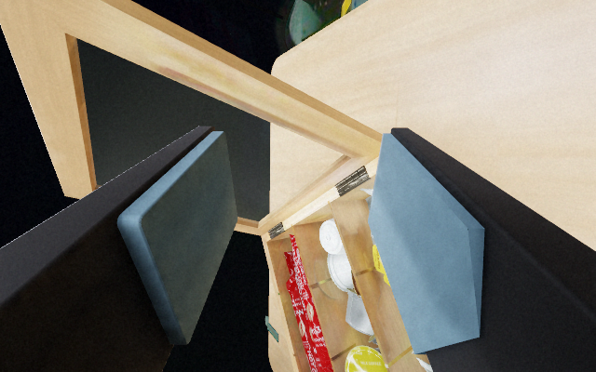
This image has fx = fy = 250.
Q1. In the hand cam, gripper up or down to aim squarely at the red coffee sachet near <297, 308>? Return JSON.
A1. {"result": "down"}

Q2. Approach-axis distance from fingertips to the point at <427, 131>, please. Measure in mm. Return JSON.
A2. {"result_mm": 176}

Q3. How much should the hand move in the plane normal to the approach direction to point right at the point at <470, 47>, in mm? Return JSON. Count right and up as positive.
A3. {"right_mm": 139, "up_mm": 33}

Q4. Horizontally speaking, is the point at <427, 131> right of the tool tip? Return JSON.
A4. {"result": true}

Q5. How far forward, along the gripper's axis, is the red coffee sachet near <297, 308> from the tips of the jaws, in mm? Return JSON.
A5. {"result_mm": 132}

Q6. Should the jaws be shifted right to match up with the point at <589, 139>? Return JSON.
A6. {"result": true}

